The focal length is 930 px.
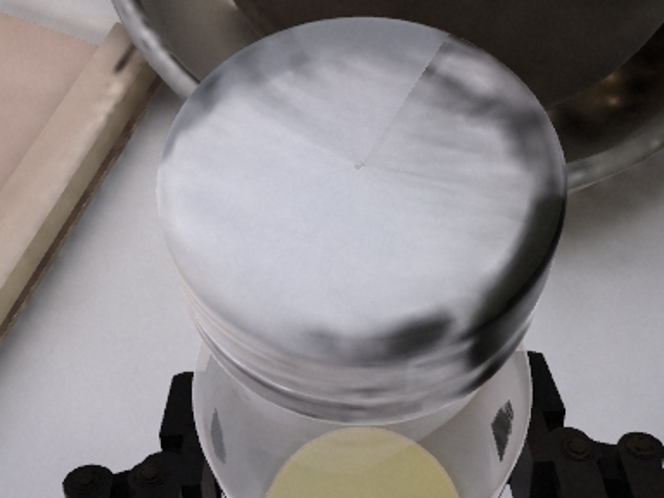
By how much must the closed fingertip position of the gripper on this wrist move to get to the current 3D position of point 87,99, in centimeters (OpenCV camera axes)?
(-9.9, -8.4, 18.7)

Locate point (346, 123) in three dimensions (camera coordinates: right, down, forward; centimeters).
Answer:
(0.1, -1.3, 9.4)

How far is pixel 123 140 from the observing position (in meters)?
0.373

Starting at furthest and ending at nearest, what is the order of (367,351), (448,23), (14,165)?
(14,165), (448,23), (367,351)

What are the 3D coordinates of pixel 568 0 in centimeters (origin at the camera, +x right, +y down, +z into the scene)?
(7.5, -7.9, 29.5)

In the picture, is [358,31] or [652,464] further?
[652,464]

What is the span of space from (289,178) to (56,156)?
0.277 meters

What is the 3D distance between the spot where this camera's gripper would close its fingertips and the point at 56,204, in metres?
0.200

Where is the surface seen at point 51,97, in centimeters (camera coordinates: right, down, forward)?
(-11.4, -6.1, 38.0)

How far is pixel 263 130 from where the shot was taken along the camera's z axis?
9.4 cm

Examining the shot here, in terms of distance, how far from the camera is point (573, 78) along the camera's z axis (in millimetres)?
347

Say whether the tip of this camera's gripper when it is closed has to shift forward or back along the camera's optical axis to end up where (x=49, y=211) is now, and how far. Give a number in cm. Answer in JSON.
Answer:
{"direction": "forward", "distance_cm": 16.2}

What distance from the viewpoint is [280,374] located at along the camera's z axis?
89 mm

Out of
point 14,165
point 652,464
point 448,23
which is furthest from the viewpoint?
point 14,165

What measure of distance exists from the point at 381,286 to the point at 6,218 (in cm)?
27.8

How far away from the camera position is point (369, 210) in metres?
0.089

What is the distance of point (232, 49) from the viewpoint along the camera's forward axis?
39.6cm

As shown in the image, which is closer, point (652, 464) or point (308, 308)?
point (308, 308)

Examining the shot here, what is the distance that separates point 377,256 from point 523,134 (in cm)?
2.0

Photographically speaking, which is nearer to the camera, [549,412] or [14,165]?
[549,412]

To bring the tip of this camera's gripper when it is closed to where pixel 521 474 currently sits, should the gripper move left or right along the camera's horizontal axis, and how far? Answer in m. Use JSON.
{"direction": "right", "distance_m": 0.026}

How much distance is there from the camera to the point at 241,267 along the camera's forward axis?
3.41 inches

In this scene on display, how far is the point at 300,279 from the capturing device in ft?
0.281

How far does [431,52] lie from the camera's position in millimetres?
98

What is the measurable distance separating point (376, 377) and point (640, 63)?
360 millimetres

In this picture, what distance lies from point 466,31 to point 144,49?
122mm
